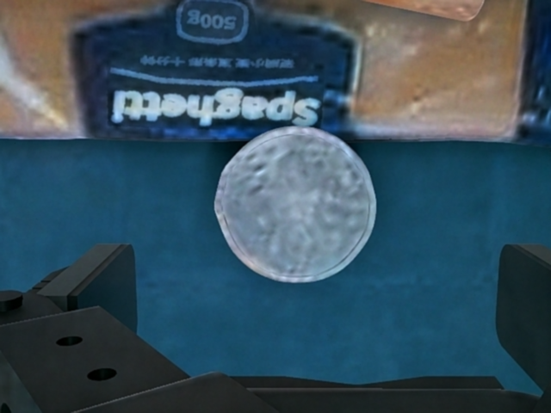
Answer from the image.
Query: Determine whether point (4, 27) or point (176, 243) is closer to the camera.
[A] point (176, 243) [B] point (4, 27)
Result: [B] point (4, 27)
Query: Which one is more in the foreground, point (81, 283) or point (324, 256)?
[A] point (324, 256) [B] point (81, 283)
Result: [B] point (81, 283)
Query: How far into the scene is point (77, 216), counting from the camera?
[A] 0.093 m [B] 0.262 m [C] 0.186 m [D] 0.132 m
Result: [B] 0.262 m
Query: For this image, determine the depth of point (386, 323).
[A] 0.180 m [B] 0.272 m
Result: [B] 0.272 m
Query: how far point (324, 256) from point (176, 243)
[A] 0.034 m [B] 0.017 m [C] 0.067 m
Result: [C] 0.067 m
